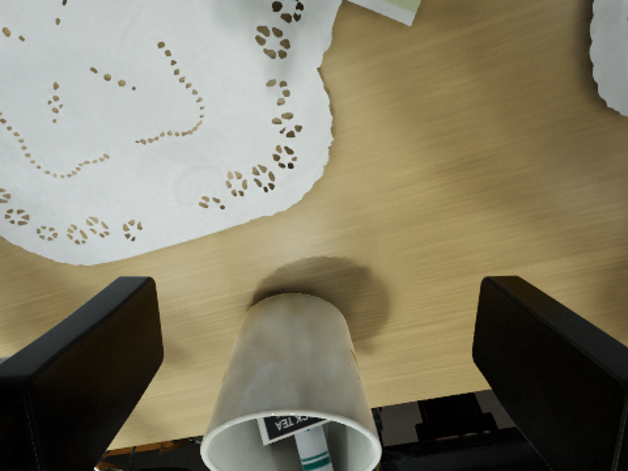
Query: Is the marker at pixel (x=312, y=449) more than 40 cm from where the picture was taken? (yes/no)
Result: no
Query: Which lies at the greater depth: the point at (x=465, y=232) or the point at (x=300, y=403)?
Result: point at (x=465, y=232)
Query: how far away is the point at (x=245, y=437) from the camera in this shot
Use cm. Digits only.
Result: 22.2
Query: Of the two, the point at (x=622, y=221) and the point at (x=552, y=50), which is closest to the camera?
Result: point at (x=552, y=50)
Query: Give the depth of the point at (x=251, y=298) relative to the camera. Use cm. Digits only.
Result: 24.3
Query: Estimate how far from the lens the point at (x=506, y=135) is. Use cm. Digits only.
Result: 17.9
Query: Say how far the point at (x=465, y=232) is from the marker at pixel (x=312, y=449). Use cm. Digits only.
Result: 15.5
